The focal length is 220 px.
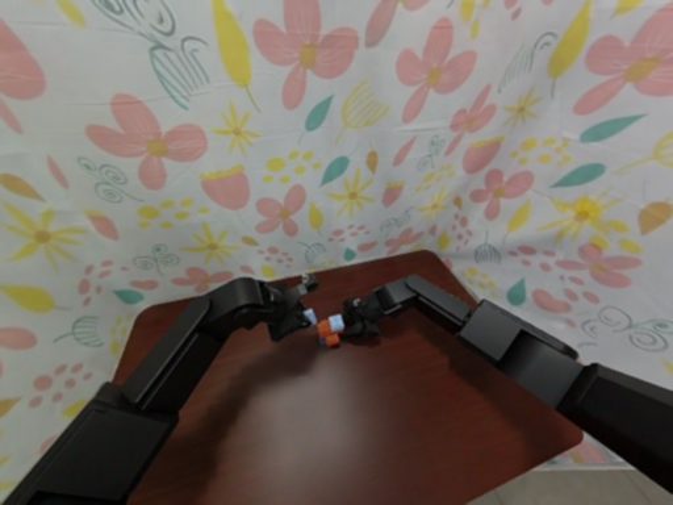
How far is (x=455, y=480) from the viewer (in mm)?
412

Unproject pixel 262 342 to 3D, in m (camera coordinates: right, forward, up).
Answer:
(-0.199, 0.585, -0.241)

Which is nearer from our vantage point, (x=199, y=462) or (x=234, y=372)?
(x=199, y=462)

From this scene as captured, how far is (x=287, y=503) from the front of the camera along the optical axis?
38.6cm

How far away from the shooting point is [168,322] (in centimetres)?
61.7

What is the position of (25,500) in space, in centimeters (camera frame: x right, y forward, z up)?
(-30.4, 21.3, -24.2)

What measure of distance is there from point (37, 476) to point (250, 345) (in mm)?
367

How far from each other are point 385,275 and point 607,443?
556 mm

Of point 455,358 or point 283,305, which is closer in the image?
point 283,305

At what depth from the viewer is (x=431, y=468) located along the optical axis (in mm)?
422

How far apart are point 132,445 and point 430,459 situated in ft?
1.629

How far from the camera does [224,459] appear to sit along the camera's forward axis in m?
0.423

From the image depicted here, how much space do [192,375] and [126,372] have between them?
366 mm

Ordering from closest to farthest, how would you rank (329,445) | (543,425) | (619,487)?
(329,445)
(543,425)
(619,487)

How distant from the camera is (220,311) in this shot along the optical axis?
0.339 metres

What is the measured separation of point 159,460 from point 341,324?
1.422ft

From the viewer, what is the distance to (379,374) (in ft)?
1.766

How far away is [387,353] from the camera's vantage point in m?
0.575

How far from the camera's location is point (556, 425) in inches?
18.74

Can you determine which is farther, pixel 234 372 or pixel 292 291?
pixel 234 372

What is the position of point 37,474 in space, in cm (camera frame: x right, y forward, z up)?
(-30.3, 22.1, -22.5)

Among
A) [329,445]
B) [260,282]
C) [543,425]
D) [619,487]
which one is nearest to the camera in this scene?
[260,282]

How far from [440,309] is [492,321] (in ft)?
0.306
